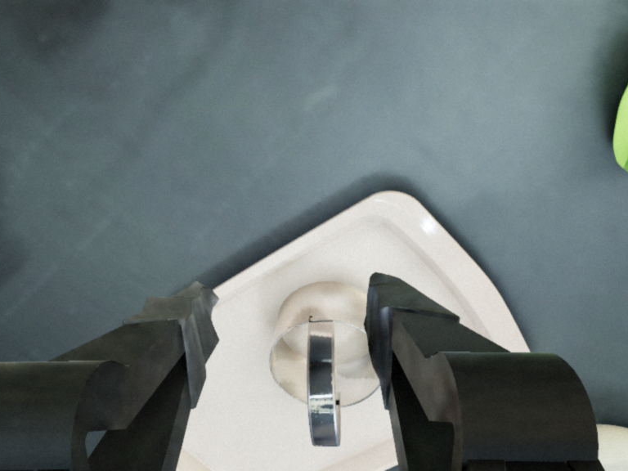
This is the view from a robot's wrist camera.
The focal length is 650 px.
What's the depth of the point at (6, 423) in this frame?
Depth: 9.2 cm.
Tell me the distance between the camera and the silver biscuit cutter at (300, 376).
Maybe 33.7 cm.
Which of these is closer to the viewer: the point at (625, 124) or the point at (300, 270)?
the point at (625, 124)
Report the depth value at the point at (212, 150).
That's 29.9 cm.
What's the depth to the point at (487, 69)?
I'd say 27.3 cm.
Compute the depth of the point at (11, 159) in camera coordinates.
30.8 cm, roughly.
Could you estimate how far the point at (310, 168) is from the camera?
I'd estimate 30.0 cm.
